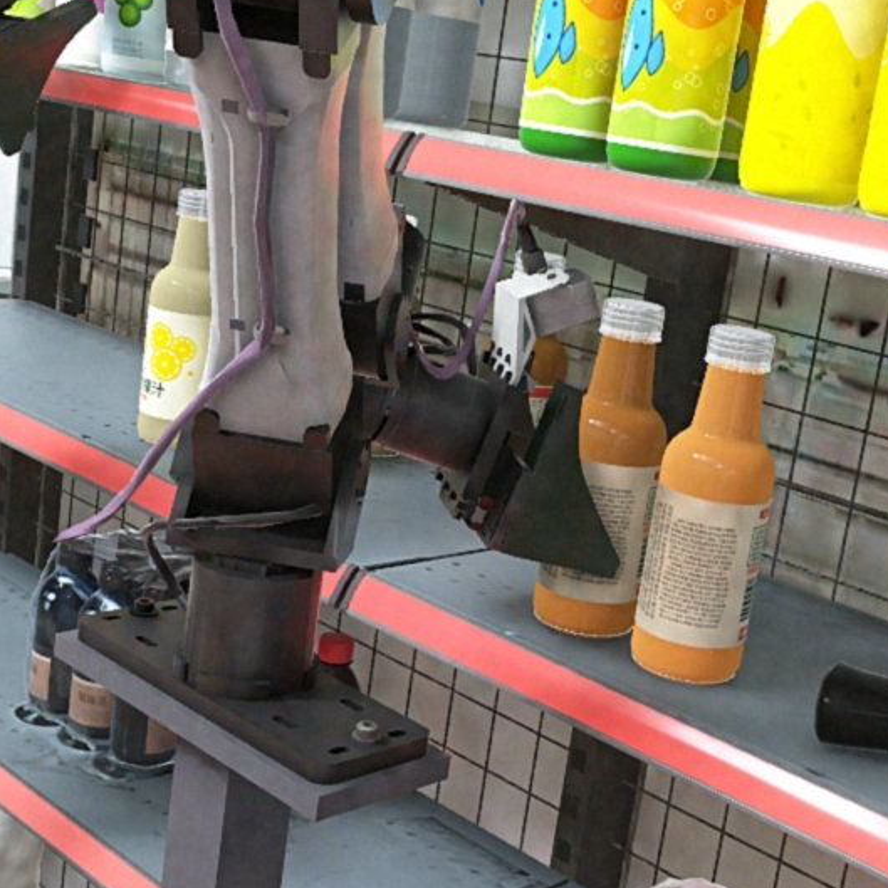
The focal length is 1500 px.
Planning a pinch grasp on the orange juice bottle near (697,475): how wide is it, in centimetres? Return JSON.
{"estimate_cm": 6.4}
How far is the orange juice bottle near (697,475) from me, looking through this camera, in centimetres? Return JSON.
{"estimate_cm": 82.1}
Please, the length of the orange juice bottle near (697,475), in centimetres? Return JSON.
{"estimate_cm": 18.4}
